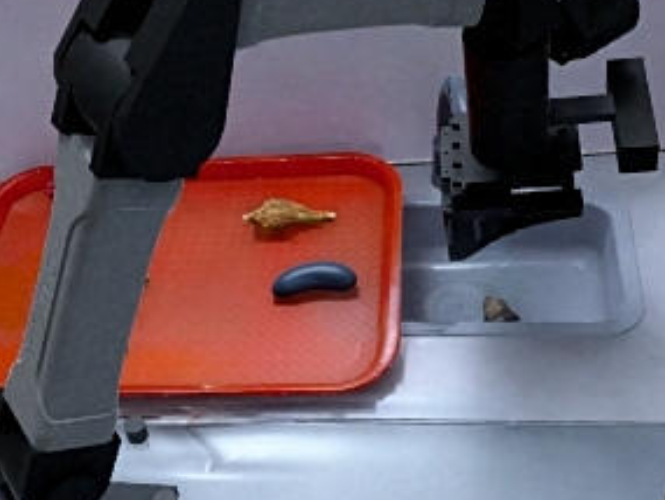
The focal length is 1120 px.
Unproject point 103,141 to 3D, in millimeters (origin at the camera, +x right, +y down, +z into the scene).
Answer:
(-120, -57, 582)

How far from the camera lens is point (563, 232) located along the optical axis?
106.5cm

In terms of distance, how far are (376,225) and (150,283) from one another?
0.21 metres

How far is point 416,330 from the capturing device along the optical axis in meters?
0.94

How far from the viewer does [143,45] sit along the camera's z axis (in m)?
0.56

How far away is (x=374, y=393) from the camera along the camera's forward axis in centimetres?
90.1

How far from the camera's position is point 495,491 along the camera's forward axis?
0.83m

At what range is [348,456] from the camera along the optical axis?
2.829ft

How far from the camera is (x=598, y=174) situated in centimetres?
107.2

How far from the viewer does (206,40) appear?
1.858ft

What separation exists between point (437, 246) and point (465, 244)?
0.697 feet

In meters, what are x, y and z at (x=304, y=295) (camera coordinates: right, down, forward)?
(-0.025, 0.040, 0.979)

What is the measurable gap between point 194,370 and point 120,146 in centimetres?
38.7

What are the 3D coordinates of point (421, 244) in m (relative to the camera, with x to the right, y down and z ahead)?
(0.085, -0.005, 1.088)

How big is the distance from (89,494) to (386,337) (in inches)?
11.90

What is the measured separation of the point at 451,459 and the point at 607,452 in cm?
11.6

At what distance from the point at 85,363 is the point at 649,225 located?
1.837ft

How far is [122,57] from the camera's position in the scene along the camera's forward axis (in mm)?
586
